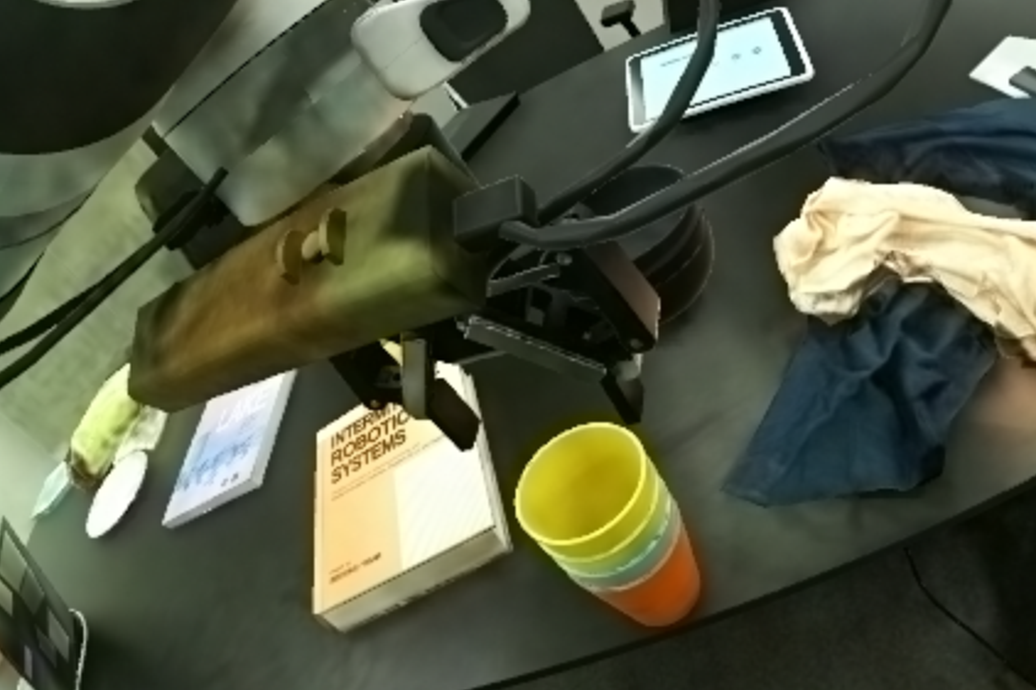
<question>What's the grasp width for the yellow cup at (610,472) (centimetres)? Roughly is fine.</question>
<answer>8 cm</answer>
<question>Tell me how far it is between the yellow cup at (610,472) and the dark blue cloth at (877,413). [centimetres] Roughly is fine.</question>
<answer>20 cm</answer>
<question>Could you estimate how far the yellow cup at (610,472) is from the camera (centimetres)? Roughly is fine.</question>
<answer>40 cm</answer>
